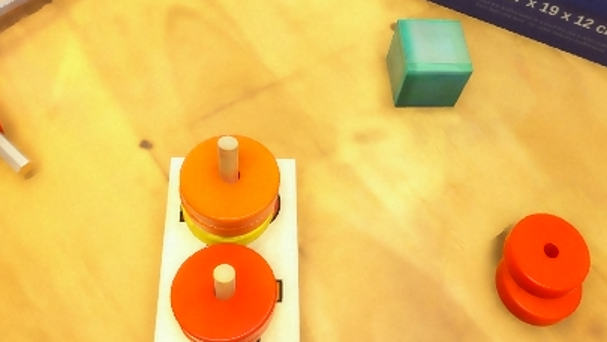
What's the minimum gripper opening that fits around the red disc near (564, 260)?
Answer: It measures about 3.5 cm.
If I'm looking through this camera, how far away is the red disc near (564, 260)?
Answer: The depth is 22.3 cm.
